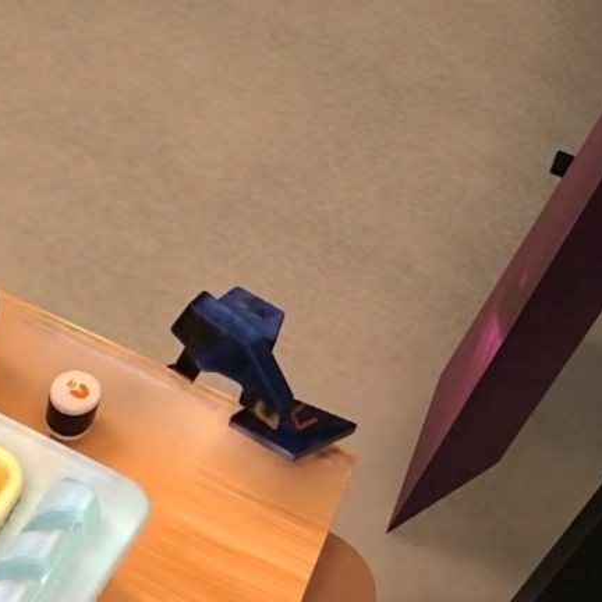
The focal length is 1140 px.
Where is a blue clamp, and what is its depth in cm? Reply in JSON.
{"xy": [234, 339], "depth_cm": 72.6}
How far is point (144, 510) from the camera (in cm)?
60.3
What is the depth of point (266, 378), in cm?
72.6
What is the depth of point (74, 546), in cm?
57.3
